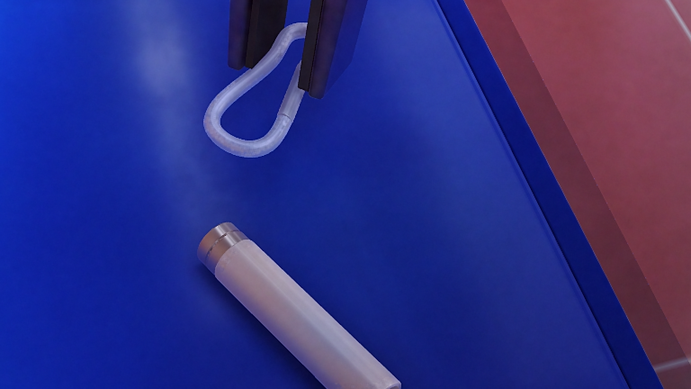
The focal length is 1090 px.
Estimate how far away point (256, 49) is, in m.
0.279
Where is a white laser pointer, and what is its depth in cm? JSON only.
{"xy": [349, 368], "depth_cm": 24.8}
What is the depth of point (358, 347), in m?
0.252
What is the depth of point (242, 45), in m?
0.277
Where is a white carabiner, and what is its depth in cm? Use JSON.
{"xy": [289, 102], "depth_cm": 27.8}
